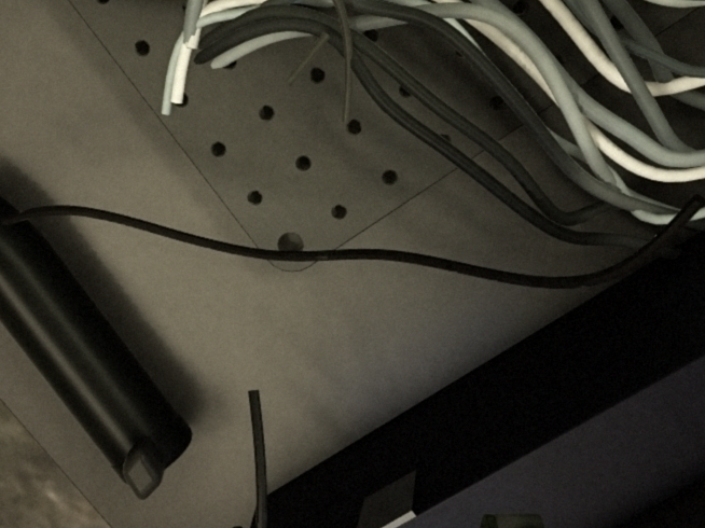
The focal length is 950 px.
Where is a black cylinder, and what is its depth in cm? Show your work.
Pixel: (101, 361)
Edge pixels: (32, 363), (100, 311)
Size in pixels = √((100 − 32)² + (363 − 311)²) = 86 px
Real size ≈ 3.8 cm
Distance from the camera = focal length × real size ÷ size in pixels = 950 × 3.8 ÷ 86 = 42.0 cm
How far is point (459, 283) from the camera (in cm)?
41.8
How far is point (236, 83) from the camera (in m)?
0.384
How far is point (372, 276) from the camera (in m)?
0.422
